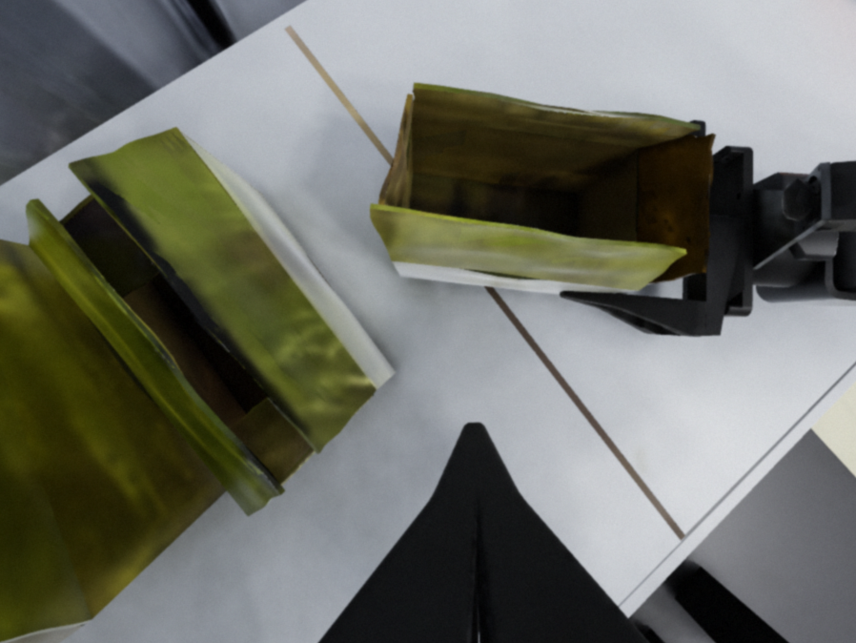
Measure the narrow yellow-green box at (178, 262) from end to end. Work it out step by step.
Physical span ≈ 15.1 cm
Edge pixels: (96, 155), (322, 449)
Span in the image = sqrt((322 - 96)^2 + (449 - 155)^2) = 371 px
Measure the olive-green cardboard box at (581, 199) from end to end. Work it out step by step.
Physical span ≈ 14.7 cm
Edge pixels: (386, 176), (709, 214)
Span in the image = sqrt((709 - 386)^2 + (214 - 176)^2) = 325 px
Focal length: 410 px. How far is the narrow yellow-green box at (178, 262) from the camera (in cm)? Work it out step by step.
Depth = focal length * physical span / span in the image = 410 * 15.1 / 371 = 16.7 cm
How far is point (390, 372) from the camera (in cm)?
26.8
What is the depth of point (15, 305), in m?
0.172
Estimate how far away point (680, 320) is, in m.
0.233
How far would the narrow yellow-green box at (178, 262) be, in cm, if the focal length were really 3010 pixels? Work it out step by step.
Depth = focal length * physical span / span in the image = 3010 * 15.1 / 371 = 122.5 cm
